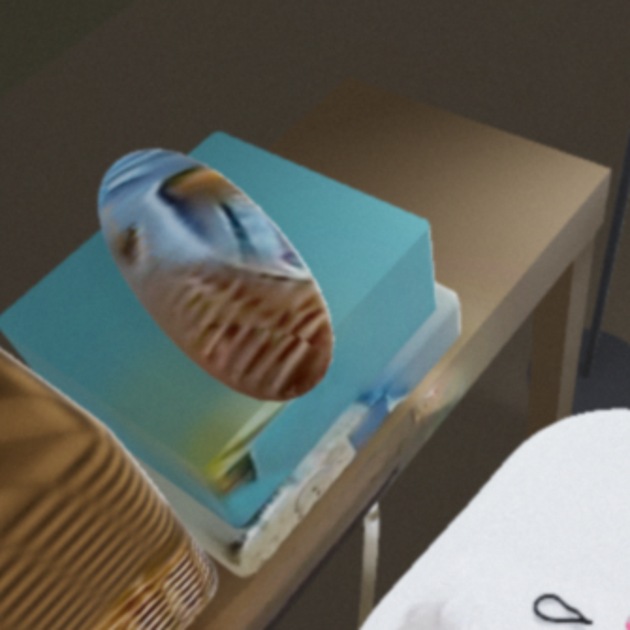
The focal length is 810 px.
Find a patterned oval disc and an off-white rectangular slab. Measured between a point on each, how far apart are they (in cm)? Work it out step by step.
Patterned oval disc: at (207, 264), depth ≈ 74.5 cm
Off-white rectangular slab: at (313, 471), depth ≈ 81.4 cm
Offset in the image plane ≈ 21.8 cm
Depth offset = 81.4 - 74.5 = 6.9 cm
Straight-line distance = sqrt(offset in the image plane^2 + depth offset^2) = sqrt(21.8^2 + 6.9^2) = 22.9 cm
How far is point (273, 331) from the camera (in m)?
0.70
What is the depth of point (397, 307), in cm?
82.2
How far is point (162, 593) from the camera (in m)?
0.71
